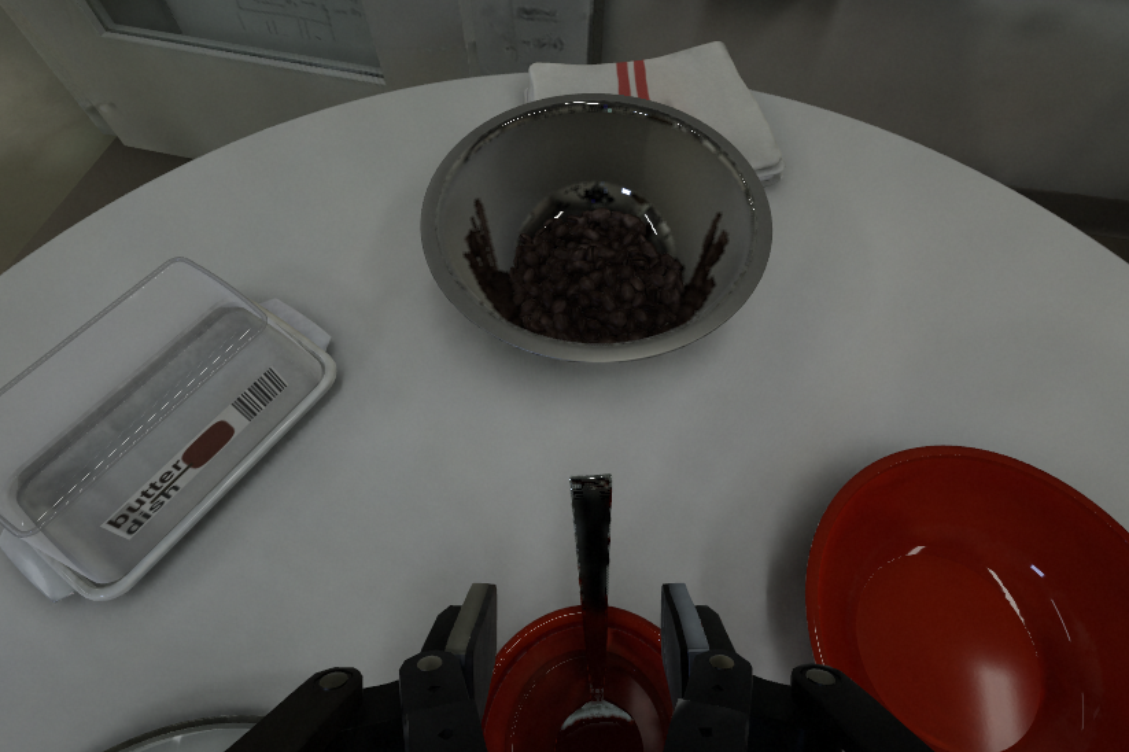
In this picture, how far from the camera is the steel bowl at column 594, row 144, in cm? 43.8 cm
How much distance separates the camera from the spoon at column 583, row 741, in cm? 27.3 cm
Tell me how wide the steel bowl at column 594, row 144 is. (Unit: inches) 7.8 in
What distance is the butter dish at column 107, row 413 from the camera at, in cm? 29.4 cm
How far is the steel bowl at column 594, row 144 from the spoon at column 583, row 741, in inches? 13.2 in
